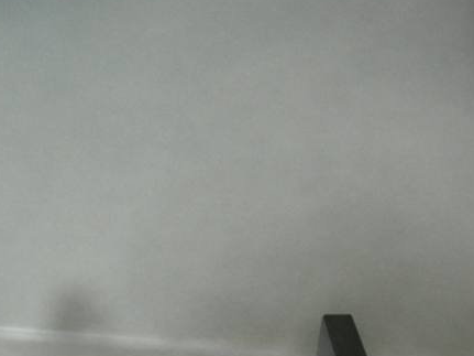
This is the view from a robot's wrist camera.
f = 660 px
Quick check: fingertips to pixel (454, 68), along the approach axis, how far (meters)? Leave out the unit. 0.12
Quick check: fingertips to pixel (102, 223), along the approach axis, how far (meters)? Leave out the unit. 0.06
Is pixel (102, 223) on the left or right of the gripper as seen in the photo? left
In this picture, pixel (454, 68) is left of the gripper or right? right
